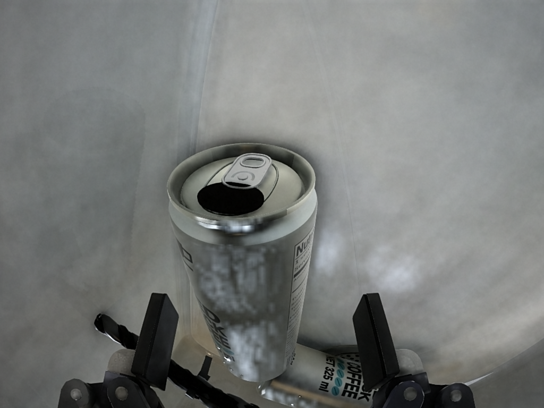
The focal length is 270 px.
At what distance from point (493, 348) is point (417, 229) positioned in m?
0.159

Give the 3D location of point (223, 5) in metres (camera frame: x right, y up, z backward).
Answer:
(-0.019, 0.079, -0.086)

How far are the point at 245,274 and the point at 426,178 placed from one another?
85mm

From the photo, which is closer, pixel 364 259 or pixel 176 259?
pixel 364 259

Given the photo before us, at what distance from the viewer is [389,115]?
0.312ft

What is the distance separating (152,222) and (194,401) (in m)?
0.262

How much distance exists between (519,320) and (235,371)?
21.2cm

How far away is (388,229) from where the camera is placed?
0.126m

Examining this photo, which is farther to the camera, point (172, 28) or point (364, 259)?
point (364, 259)

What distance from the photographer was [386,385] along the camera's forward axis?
0.074 metres

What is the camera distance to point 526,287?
0.364ft

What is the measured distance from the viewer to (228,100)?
4.43 inches

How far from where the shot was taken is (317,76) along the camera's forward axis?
96 millimetres

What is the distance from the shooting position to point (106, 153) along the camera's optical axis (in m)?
0.080

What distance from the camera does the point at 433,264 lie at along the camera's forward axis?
0.128 metres

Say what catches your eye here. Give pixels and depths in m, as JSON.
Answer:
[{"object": "silver can", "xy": [221, 229], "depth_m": 0.080}]

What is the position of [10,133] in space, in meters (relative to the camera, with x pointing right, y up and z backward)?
(-0.062, 0.017, -0.041)

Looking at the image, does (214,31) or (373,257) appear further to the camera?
(373,257)
